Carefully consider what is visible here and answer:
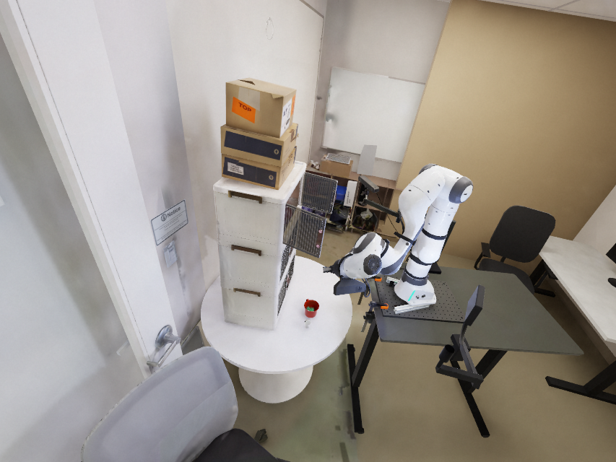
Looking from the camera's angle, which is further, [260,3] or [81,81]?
[260,3]

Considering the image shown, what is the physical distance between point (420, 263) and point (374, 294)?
326 mm

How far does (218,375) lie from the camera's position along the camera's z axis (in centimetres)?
111.0

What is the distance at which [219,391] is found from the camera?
114.0 cm

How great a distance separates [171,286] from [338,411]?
1404 millimetres

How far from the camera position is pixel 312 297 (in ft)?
5.741

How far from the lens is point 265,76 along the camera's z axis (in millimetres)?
1799

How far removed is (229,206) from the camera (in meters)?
1.128

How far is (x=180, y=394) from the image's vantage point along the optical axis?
1.027 metres

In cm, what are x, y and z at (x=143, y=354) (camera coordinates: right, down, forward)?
(-60.9, 46.4, 106.6)

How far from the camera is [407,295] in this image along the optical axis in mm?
1337

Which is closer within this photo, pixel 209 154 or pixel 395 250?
pixel 395 250

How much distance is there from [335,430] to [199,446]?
2.972 ft

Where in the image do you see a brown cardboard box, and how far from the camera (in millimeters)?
[248,144], 1067 millimeters

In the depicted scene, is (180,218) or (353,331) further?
(353,331)

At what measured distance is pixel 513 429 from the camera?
1809mm

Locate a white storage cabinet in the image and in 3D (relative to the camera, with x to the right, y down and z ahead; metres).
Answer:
[248,260], at (-0.266, 0.138, 1.268)

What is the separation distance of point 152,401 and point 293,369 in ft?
1.997

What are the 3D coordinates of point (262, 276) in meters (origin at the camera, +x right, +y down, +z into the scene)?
(-0.210, 0.219, 1.307)
